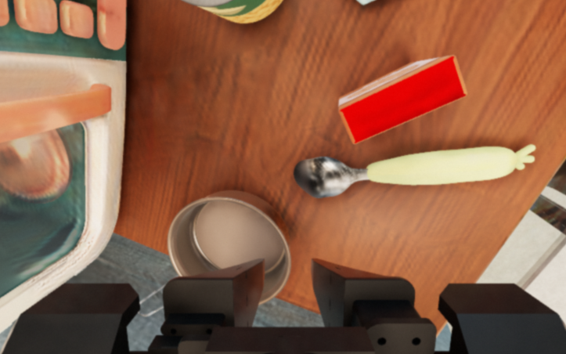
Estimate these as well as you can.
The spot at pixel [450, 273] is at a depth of 0.22 metres.
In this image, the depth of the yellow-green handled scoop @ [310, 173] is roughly 0.20 metres.
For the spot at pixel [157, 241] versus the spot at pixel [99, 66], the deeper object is the spot at pixel [157, 241].
